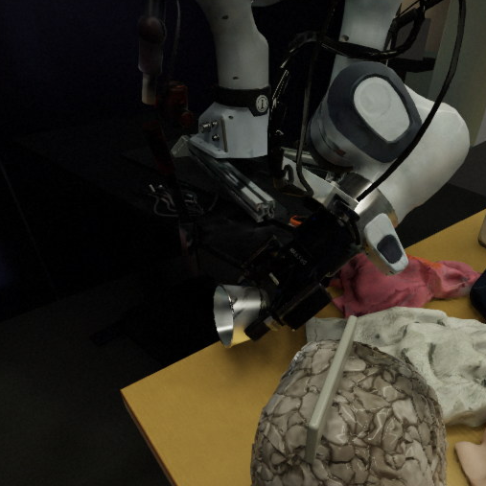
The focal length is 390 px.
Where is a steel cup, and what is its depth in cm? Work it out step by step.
Position in the image: (233, 300)
Edge pixels: (238, 343), (243, 285)
Apparent size = sqrt((243 - 238)^2 + (343 - 285)^2) = 58 px
Actual size ≈ 7.0 cm
Depth = focal length * actual size / apparent size = 390 * 7.0 / 58 = 47.1 cm
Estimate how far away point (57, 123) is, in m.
1.440
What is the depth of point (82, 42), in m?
1.377
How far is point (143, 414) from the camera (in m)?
0.457
